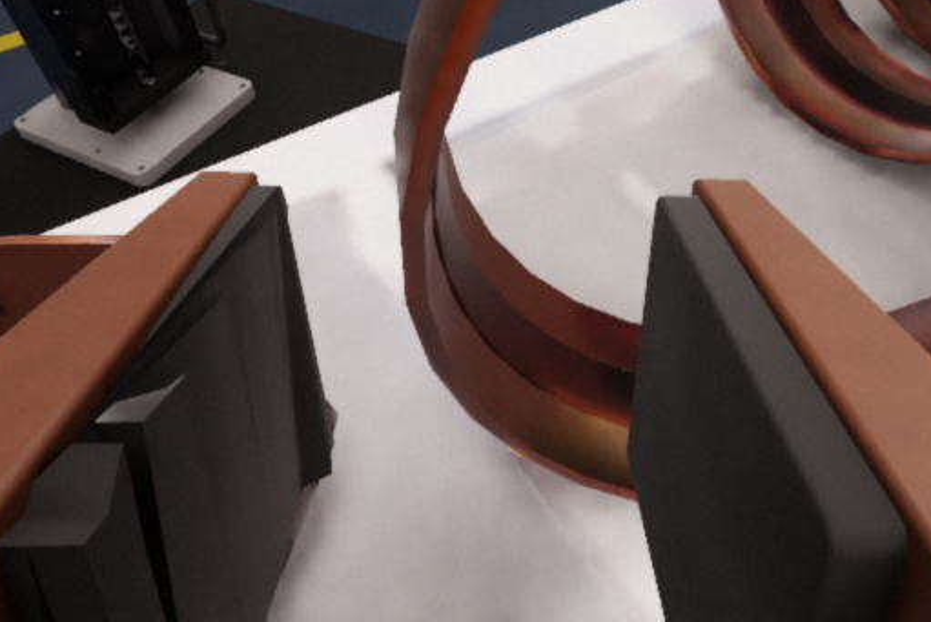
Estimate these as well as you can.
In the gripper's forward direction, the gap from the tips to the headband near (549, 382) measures 6.9 cm.
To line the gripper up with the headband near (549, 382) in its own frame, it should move 1.2 cm right and 5.3 cm down.
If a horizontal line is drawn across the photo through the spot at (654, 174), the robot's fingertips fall below it.
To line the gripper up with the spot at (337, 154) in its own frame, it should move 4.7 cm left and 4.4 cm down.
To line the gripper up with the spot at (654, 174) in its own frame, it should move 4.8 cm right and 4.4 cm down.
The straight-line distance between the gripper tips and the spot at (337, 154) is 19.2 cm.
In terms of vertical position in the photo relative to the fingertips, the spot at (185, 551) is further down.
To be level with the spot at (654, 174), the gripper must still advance 16.3 cm.
